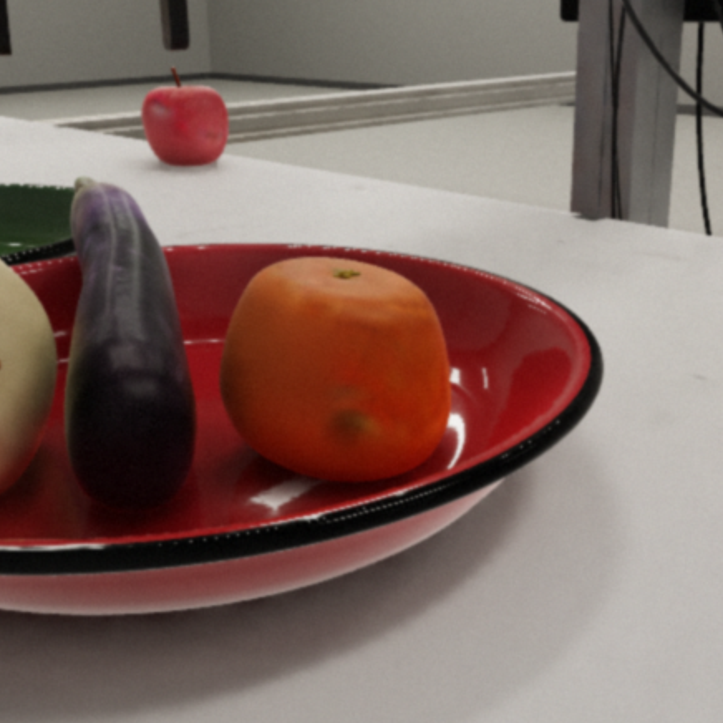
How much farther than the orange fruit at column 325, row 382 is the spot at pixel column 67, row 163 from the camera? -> 62.0cm.
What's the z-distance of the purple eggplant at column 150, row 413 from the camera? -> 24.6cm.
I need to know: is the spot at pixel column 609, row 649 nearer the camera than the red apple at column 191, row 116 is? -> Yes.
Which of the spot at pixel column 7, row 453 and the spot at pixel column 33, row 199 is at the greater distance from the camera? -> The spot at pixel column 33, row 199.
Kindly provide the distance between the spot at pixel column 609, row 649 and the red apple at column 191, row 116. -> 68.1cm.
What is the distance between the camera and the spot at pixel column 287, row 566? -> 20.9cm.
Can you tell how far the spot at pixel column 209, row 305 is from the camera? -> 40.2cm.
